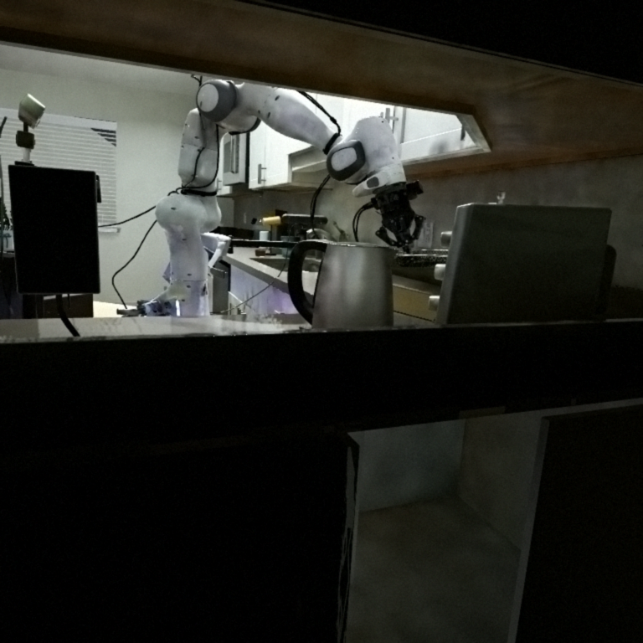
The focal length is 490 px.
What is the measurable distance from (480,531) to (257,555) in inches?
50.96

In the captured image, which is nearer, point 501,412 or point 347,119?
point 501,412

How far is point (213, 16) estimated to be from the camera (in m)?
0.544

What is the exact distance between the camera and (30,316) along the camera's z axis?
1279 millimetres

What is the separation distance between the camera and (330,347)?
1.839 ft

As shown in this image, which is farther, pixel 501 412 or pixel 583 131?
pixel 583 131

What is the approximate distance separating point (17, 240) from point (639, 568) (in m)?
1.082

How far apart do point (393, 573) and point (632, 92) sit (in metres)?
1.335

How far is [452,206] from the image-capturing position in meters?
1.894

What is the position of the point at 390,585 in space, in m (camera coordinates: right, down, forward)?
(0.199, 0.761, 1.403)

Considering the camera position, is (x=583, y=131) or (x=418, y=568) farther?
(x=418, y=568)

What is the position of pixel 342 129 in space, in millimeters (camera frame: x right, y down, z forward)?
(88, -820, 2079)

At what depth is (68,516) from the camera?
0.535m

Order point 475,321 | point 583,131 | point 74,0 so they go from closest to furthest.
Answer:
point 74,0 → point 475,321 → point 583,131

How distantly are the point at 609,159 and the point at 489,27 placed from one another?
36.35 inches

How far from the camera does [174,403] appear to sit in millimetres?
509

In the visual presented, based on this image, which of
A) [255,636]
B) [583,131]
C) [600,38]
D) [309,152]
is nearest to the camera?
[600,38]

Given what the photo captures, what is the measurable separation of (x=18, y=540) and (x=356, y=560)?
3.880 feet

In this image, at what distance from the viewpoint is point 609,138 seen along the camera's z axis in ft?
3.639

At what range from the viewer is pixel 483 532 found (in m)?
1.670

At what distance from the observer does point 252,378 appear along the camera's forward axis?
534 mm

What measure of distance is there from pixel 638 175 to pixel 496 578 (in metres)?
1.185

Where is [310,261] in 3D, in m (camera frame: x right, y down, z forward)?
(-0.069, -0.363, 2.953)
